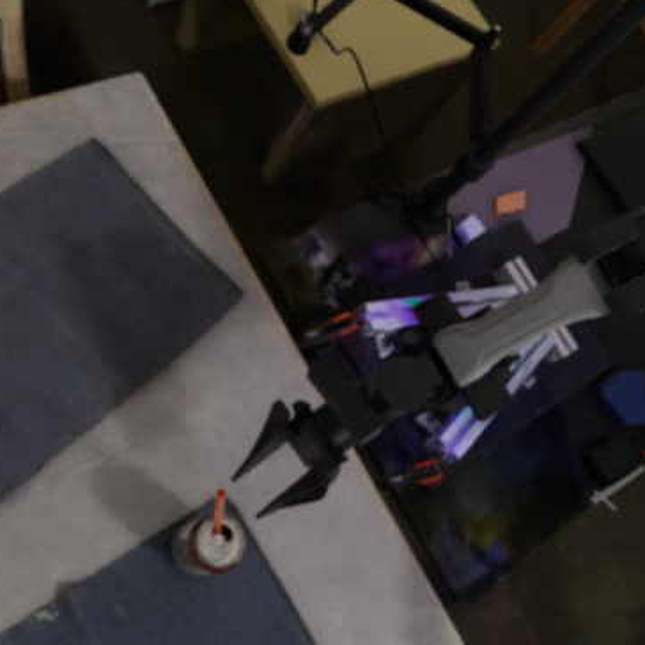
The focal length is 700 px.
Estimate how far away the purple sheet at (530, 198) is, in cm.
136.9
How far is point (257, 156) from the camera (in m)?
2.046
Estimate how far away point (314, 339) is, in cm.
102.0
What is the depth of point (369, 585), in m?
0.936
